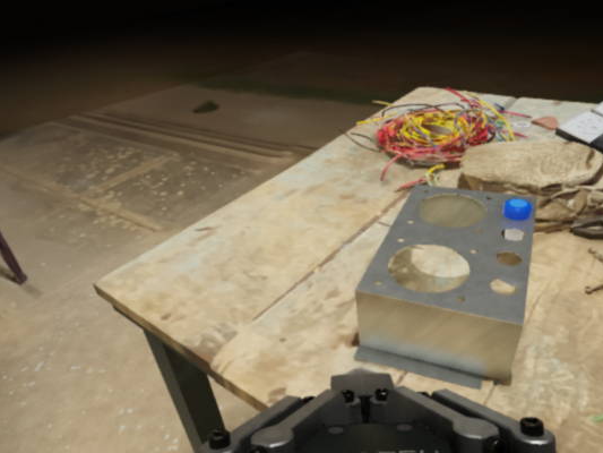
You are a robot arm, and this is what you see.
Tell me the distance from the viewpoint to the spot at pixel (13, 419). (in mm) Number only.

1317

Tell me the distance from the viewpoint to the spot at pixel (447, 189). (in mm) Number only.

519

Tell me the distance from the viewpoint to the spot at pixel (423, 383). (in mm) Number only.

373

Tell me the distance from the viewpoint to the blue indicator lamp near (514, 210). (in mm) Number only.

445

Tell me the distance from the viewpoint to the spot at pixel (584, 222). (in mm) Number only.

516

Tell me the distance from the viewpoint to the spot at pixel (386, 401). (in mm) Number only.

153

